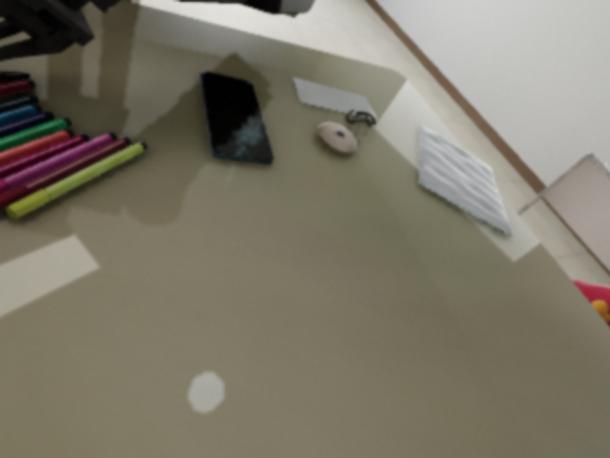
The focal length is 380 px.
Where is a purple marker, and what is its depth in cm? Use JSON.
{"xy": [13, 130], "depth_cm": 32.6}
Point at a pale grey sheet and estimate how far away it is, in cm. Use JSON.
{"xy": [455, 175], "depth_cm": 61.6}
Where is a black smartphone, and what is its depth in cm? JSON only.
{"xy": [229, 140], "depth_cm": 43.9}
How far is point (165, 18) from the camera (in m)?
0.582
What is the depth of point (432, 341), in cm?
37.8
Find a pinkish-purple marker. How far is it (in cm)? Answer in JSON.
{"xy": [25, 175], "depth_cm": 30.1}
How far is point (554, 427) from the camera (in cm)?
37.2
